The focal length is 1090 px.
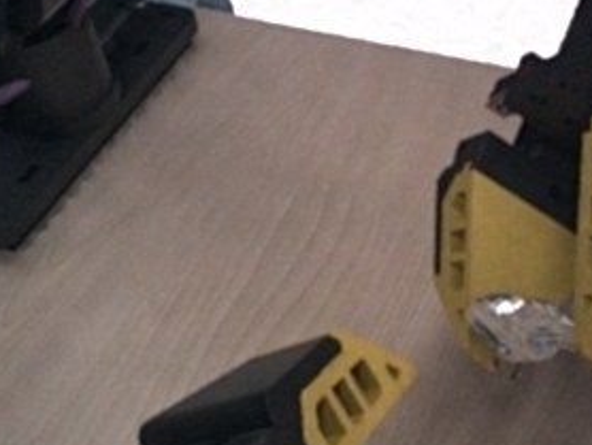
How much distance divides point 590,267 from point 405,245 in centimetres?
24.7

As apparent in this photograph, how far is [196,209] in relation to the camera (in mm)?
579

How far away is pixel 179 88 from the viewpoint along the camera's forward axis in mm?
652

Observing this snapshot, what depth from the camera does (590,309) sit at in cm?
28.7

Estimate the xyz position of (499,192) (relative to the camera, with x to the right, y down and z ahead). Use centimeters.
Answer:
(6.7, -1.0, 35.9)

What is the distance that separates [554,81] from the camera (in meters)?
0.32

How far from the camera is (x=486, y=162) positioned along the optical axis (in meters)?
0.36

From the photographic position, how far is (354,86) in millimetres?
630

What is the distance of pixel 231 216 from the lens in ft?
1.88

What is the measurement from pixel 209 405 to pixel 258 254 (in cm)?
29.3

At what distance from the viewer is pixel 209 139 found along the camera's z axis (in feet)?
2.02

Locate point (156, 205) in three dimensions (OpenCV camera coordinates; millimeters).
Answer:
(-72, -9, 586)

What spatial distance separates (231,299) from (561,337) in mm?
250

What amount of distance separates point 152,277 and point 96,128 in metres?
0.10

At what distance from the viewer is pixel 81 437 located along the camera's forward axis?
1.605 ft

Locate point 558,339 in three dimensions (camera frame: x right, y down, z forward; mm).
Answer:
(75, 34, 307)

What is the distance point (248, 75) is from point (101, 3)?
0.11 metres
